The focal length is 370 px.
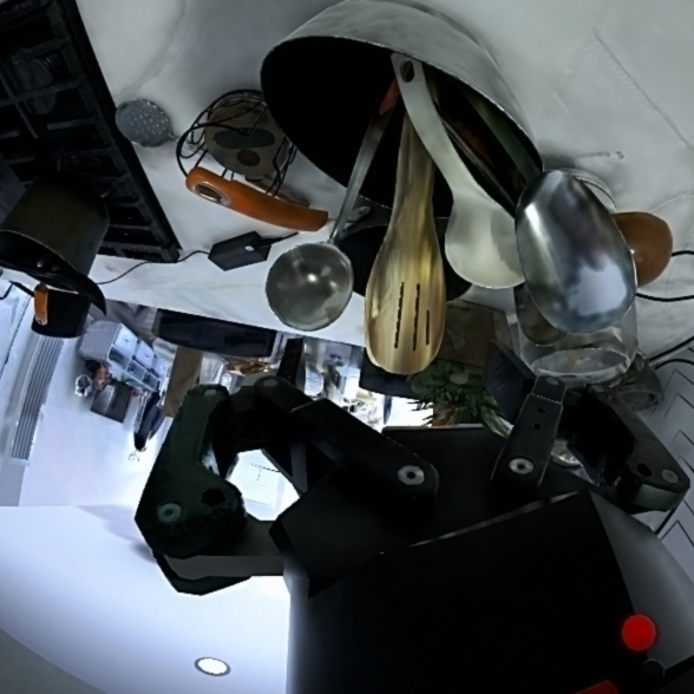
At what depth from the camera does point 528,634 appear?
26mm

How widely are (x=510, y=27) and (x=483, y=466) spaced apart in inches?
13.77

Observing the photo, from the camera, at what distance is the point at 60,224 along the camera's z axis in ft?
1.289

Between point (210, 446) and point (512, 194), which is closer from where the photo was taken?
point (210, 446)

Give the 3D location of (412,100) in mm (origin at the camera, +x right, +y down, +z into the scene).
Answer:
(40, -150, 188)

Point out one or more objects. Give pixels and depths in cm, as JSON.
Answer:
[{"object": "white spoon", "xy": [477, 249], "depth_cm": 28.0}, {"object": "stove grate", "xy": [126, 176], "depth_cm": 43.9}, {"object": "slotted turner", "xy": [407, 261], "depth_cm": 24.9}, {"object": "steel ladle", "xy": [298, 294], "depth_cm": 29.7}, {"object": "black pot", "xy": [64, 204], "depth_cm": 39.6}, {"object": "steel spoon", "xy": [554, 237], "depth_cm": 19.5}]

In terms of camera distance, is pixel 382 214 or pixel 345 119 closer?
pixel 345 119

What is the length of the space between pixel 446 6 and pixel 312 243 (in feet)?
0.805

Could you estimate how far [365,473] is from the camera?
7.5 cm

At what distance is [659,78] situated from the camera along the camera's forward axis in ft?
0.629

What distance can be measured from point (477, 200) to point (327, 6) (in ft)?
0.736

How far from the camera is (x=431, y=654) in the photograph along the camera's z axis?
0.029 m

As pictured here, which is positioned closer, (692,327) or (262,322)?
(692,327)

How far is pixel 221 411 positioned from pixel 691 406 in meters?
0.937

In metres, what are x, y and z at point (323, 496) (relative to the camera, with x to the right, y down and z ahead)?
(-0.005, 0.032, 0.075)

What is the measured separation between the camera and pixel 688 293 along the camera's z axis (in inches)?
17.80

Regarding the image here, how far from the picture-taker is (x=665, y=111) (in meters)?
0.219

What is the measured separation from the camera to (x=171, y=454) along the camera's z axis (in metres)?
0.080
